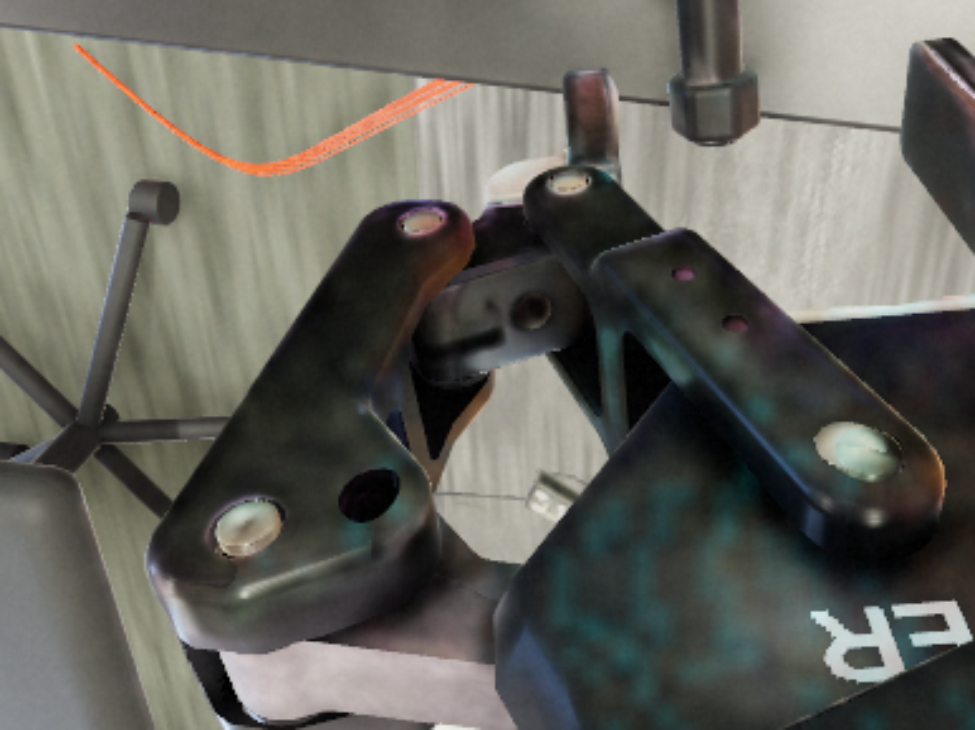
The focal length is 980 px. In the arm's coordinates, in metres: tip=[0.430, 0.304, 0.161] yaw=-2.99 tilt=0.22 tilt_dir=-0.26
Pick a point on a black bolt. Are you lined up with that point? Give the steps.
Black bolt: at (721, 89)
Where the gripper would land: (755, 5)
Gap right in the picture ~ -0.007 m
Gap up in the picture ~ -0.013 m
Picture right, in the arm's axes = (cos(yaw), sin(yaw)) = (cos(-2.99), sin(-2.99)) = (-0.989, -0.151)
Picture up, in the arm's axes = (-sin(yaw), cos(yaw)) = (0.151, -0.989)
Move = gap right * picture right + gap up * picture up = -0.007 * (-0.989, -0.151) + (-0.013) * (0.151, -0.989) = (0.005, 0.014) m
Goal = tip + move = (0.430, 0.304) + (0.005, 0.014) = (0.435, 0.318) m
Distance to move = sqrt(0.005**2 + 0.014**2) = 0.015 m
Lined up (within 0.02 m)? 0.015 < 0.02, so yes
